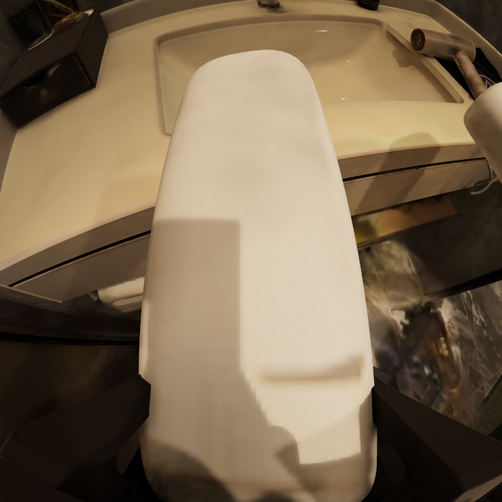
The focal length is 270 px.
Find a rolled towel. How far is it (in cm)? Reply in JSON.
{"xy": [296, 443], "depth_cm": 6.0}
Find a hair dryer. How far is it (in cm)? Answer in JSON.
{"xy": [455, 53], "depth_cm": 34.5}
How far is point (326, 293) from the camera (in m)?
0.075
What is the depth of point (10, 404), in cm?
25.9
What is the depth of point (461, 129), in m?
0.321
